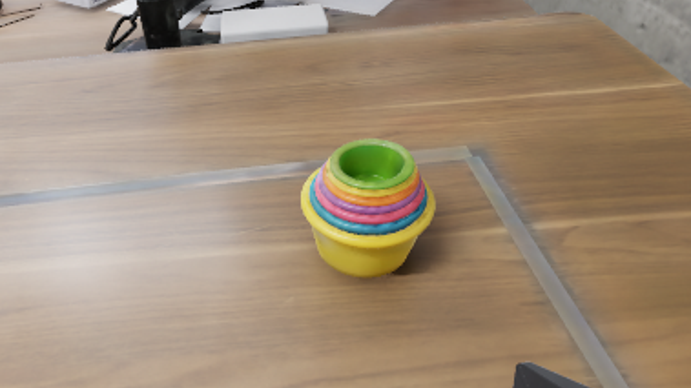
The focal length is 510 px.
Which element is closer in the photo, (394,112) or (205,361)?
(205,361)

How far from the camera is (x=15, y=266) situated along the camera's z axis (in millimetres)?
338

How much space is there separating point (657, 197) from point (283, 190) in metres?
0.282

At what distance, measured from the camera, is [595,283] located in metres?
0.359

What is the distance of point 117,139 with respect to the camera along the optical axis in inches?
18.12

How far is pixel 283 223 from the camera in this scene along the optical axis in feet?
1.266

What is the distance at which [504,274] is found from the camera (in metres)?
0.360

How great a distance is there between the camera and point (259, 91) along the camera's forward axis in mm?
530

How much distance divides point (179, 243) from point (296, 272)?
9.3 centimetres

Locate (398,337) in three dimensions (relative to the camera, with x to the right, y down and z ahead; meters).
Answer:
(0.030, 0.089, 0.316)

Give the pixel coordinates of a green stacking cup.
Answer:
(349, 161)

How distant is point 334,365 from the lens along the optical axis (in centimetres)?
29.9

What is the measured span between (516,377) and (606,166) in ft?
1.265

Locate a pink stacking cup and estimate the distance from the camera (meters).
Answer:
[403, 214], 0.315 meters

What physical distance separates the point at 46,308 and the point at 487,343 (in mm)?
286

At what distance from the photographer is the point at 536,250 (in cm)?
37.8

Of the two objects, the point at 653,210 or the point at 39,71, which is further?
the point at 39,71

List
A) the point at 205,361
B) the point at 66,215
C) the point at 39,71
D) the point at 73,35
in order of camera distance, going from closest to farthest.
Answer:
the point at 205,361 < the point at 66,215 < the point at 39,71 < the point at 73,35

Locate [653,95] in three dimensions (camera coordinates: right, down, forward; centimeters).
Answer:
(28.2, -9.0, 53.7)
